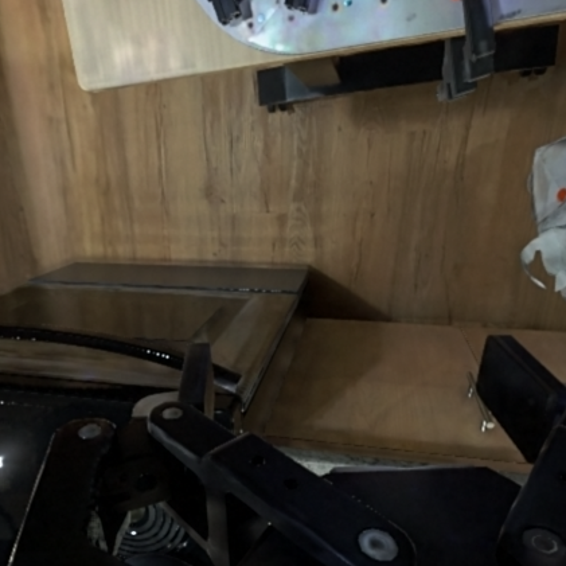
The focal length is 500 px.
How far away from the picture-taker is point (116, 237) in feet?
5.194

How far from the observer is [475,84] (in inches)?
22.28

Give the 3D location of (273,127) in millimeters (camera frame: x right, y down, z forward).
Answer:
(-39, -395, 1446)

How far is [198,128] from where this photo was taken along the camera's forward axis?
1475 mm

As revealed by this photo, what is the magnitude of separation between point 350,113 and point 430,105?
196 millimetres

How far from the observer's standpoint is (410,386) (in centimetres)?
101.1

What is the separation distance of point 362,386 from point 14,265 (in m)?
1.284

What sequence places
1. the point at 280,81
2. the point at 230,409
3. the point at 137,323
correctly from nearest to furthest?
the point at 230,409, the point at 137,323, the point at 280,81

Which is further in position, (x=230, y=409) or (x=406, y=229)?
(x=406, y=229)

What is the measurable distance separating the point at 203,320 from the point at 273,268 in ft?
1.790

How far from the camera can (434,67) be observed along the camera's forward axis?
122.4 centimetres

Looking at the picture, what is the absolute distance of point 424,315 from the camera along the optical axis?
149.5 centimetres

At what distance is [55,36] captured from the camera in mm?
1479

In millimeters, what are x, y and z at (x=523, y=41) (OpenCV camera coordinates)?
(484, -476, 1194)

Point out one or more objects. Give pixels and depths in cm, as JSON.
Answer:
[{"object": "brown wooden panel", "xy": [366, 403], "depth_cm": 93.3}]

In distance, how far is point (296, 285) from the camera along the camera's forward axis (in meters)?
1.305

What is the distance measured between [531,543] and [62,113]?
1.686 metres

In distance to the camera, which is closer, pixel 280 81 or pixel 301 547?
pixel 301 547
